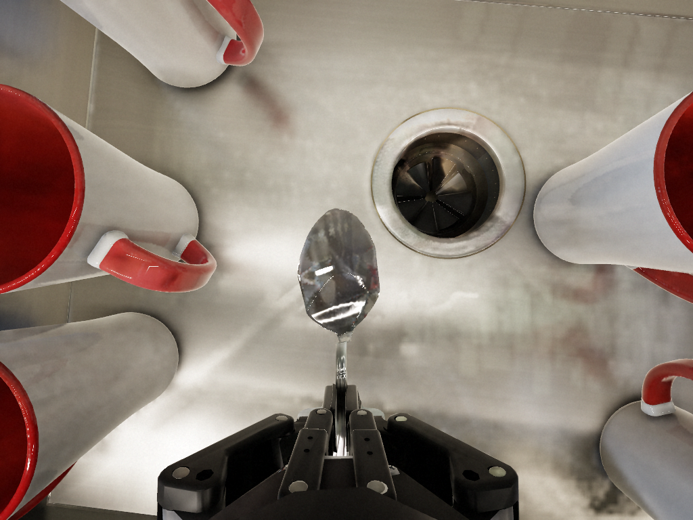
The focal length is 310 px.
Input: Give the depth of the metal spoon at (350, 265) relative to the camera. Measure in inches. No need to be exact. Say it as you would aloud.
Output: eight inches
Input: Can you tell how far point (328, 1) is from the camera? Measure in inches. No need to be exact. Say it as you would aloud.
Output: nine inches
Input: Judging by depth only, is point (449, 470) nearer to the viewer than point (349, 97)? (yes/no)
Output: yes
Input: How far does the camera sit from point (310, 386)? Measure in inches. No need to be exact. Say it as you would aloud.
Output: nine inches
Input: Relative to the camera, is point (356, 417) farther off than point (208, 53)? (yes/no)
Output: no
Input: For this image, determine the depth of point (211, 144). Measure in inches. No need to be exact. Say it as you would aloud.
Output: ten inches
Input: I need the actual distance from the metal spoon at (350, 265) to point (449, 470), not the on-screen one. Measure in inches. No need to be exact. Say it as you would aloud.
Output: five inches
